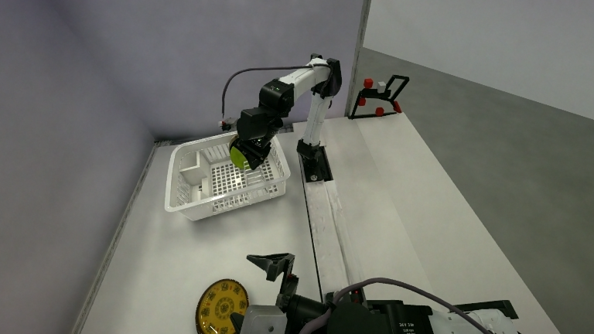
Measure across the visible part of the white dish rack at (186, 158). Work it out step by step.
Physical size ≈ 31.9 cm
Edges: (212, 136), (232, 209)
Apparent size = √((232 - 212)² + (209 - 136)²) = 76 px
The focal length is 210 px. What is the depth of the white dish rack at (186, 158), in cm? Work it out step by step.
Distance = focal length · physical size / apparent size = 210 · 31.9 / 76 = 88.1 cm
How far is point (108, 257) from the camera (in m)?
0.758
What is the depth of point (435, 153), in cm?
195.9
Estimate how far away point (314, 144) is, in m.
0.808
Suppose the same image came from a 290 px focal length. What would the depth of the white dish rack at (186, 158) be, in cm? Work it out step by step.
Distance = focal length · physical size / apparent size = 290 · 31.9 / 76 = 121.7 cm
